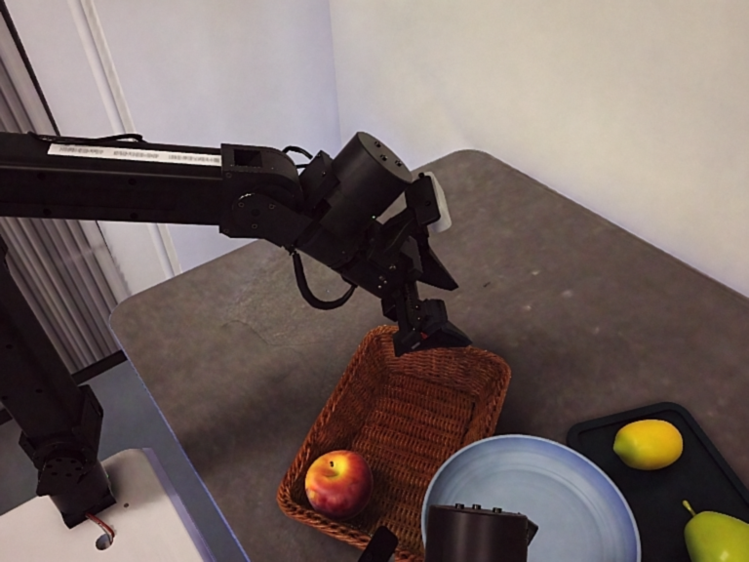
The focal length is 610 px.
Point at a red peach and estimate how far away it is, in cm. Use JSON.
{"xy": [335, 477], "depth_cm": 64.6}
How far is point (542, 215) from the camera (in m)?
1.095
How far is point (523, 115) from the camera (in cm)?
114.3
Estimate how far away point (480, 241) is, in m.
1.051
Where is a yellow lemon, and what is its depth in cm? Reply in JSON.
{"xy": [649, 445], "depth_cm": 68.1}
